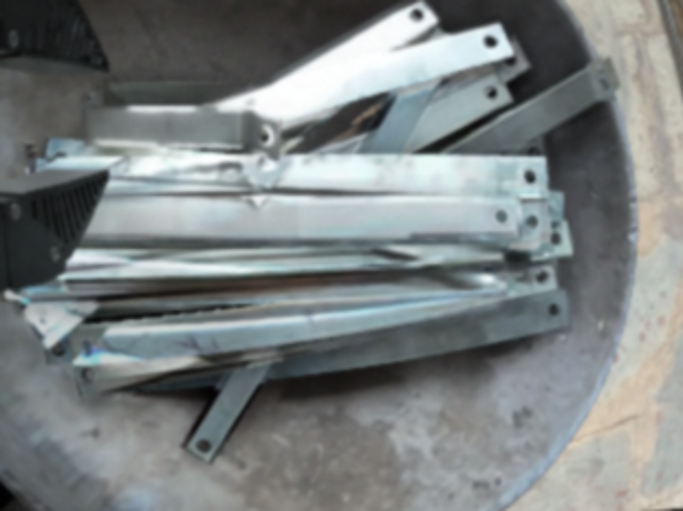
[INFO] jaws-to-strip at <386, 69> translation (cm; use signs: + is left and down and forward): -12.4, -2.2, 4.6
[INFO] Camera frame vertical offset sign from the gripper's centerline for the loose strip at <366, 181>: down
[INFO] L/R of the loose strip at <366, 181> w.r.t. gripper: right
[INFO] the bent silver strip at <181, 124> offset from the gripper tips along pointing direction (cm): 3.2
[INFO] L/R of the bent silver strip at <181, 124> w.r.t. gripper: right
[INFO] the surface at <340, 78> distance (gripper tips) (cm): 11.4
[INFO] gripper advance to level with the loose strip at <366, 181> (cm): 2.9
